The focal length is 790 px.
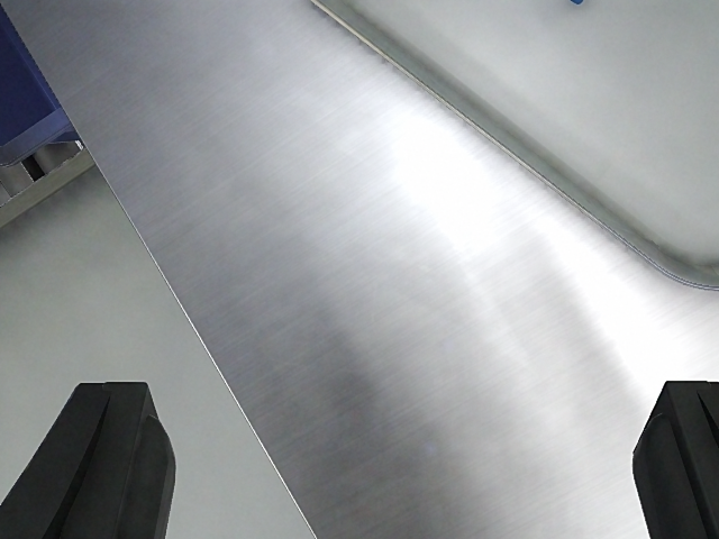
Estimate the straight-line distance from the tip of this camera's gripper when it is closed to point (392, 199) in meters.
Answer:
0.192

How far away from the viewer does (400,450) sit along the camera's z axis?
0.317 metres

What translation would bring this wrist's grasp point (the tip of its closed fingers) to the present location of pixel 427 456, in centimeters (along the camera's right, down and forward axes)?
(2.0, 5.1, 18.6)

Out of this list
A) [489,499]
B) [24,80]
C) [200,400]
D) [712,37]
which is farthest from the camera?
[200,400]

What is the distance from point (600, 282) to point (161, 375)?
38.18 inches

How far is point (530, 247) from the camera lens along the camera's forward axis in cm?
30.6

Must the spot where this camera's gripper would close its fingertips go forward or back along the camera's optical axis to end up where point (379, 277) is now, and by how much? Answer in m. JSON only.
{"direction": "forward", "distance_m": 0.187}

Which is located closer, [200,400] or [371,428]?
[371,428]

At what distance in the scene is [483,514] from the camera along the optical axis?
313 mm

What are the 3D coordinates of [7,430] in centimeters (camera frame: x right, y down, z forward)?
(-54.7, 25.0, 122.4)

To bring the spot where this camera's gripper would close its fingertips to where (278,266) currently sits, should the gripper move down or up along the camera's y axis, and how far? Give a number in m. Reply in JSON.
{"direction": "up", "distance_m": 0.025}

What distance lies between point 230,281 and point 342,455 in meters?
0.085

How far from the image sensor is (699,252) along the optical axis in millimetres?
292

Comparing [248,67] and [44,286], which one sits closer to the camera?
[248,67]

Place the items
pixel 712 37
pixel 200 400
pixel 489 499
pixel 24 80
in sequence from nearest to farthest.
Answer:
pixel 712 37 → pixel 489 499 → pixel 24 80 → pixel 200 400

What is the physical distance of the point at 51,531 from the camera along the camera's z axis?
0.335 feet

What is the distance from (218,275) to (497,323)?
116 millimetres

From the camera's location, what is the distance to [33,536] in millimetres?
100

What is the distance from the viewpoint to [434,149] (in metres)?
0.310

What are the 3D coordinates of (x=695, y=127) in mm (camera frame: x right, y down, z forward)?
(124, -52, 291)

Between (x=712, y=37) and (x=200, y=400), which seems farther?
(x=200, y=400)

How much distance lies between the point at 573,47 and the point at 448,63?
47 millimetres

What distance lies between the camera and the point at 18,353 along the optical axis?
3.988 ft

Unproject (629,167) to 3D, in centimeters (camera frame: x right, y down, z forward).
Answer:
(10.1, -3.8, 29.5)

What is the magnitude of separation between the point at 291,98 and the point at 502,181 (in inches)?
3.59

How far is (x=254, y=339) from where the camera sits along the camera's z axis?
0.326 metres

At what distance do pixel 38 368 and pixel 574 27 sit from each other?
43.56 inches
